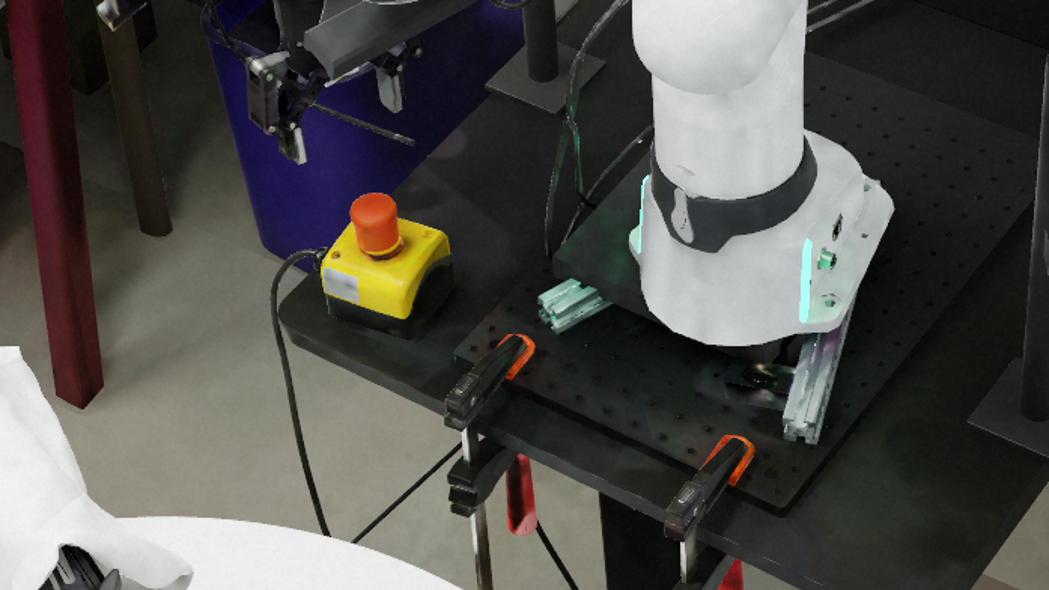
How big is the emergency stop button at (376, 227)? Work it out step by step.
Physical span ≈ 4.6 cm
Edges: (369, 194), (382, 251)
Span in pixels = √((382 − 369)² + (251 − 194)²) = 58 px
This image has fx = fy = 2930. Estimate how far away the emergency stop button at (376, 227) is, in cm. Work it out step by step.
Distance = focal length × physical span / span in pixels = 2930 × 4.6 / 58 = 232.4 cm
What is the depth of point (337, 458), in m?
3.378
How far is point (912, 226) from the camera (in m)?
2.373
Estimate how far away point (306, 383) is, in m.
3.467
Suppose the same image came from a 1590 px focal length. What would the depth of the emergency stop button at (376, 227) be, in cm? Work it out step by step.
Distance = focal length × physical span / span in pixels = 1590 × 4.6 / 58 = 126.1 cm
